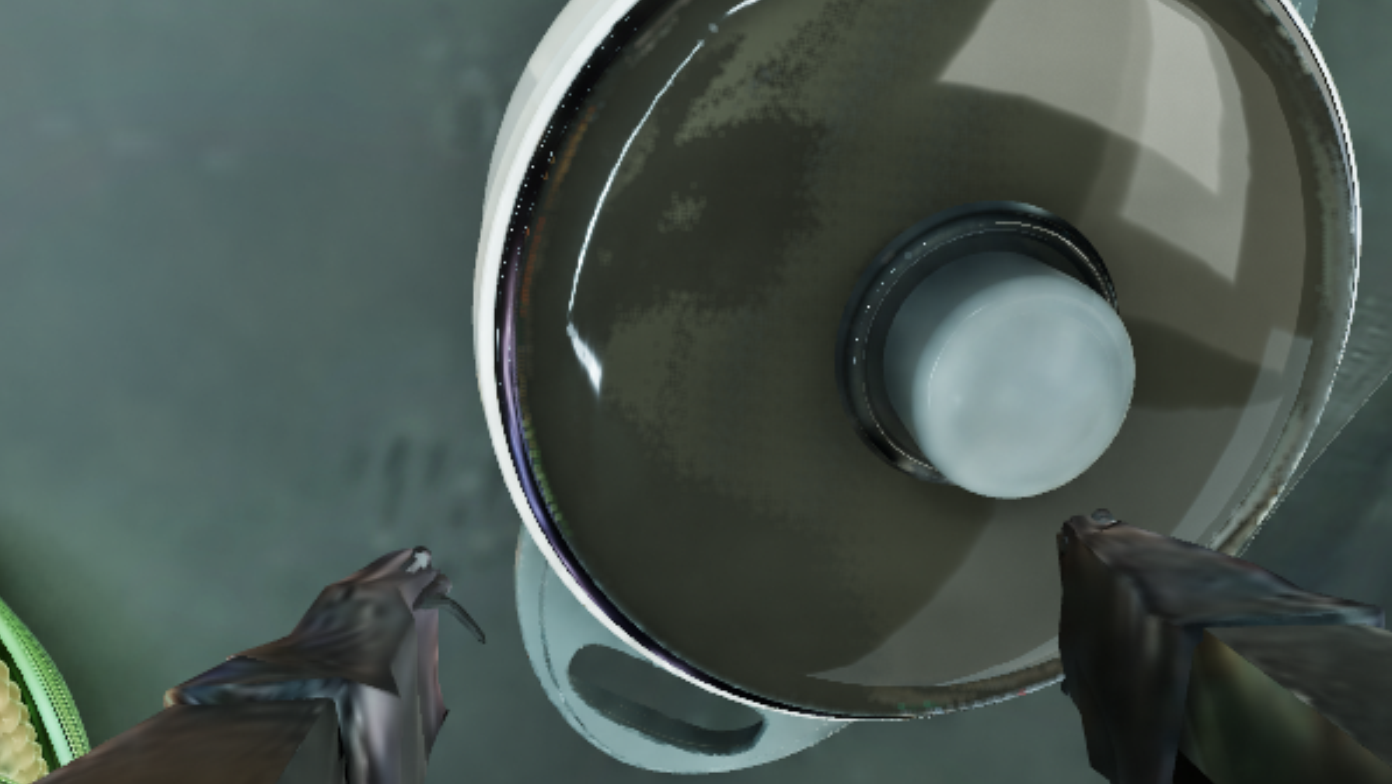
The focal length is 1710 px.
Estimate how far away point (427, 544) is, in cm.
27.7
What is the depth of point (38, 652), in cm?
25.1
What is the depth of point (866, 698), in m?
0.223
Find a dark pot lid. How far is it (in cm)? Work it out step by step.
Position in the image: (882, 381)
Edges: (554, 552), (1288, 11)
Apparent size = √((1288 - 554)² + (552 - 11)²) = 912 px
Actual size ≈ 10.9 cm
Distance = focal length · actual size / apparent size = 1710 · 10.9 / 912 = 20.4 cm
